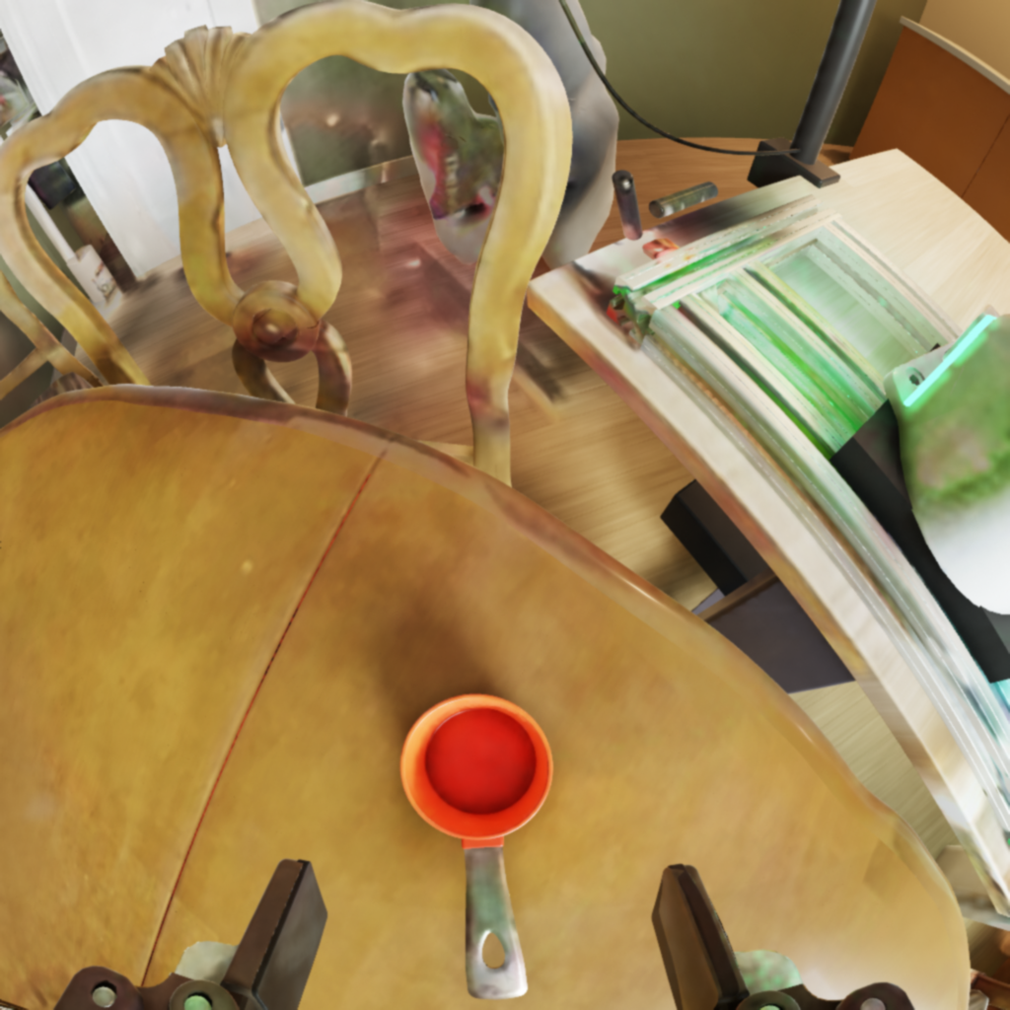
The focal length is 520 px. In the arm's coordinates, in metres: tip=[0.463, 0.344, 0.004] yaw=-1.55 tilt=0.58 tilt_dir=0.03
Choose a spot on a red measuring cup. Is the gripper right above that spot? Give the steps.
Red measuring cup: at (483, 749)
Going straight down, the gripper lands at: (495, 807)
Error right in the picture ≈ -0.005 m
Error up in the picture ≈ 0.025 m
Picture right, in the arm's axes = (cos(yaw), sin(yaw)) = (cos(-1.55), sin(-1.55)) = (0.021, -1.000)
Picture up, in the arm's axes = (-sin(yaw), cos(yaw)) = (1.000, 0.021)
Move = error right × picture right + error up × picture up = -0.005 × (0.021, -1.000) + 0.025 × (1.000, 0.021) = (0.025, 0.006) m
Target = tip + move = (0.463, 0.344) + (0.025, 0.006) = (0.488, 0.350) m
Distance to move = √(0.025² + 0.006²) = 0.026 m
Lined up (within 0.02 m)? 0.026 ≥ 0.02, so no
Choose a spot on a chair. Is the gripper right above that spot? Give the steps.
Chair: at (255, 71)
Going straight down, the gripper lands at: (495, 807)
Error right in the picture ≈ -0.148 m
Error up in the picture ≈ 0.361 m
Picture right, in the arm's axes = (cos(yaw), sin(yaw)) = (cos(-1.55), sin(-1.55)) = (0.021, -1.000)
Picture up, in the arm's axes = (-sin(yaw), cos(yaw)) = (1.000, 0.021)
Move = error right × picture right + error up × picture up = -0.148 × (0.021, -1.000) + 0.361 × (1.000, 0.021) = (0.358, 0.156) m
Target = tip + move = (0.463, 0.344) + (0.358, 0.156) = (0.821, 0.500) m
Distance to move = √(0.358² + 0.156²) = 0.391 m
Lined up (within 0.02 m)? 0.391 ≥ 0.02, so no
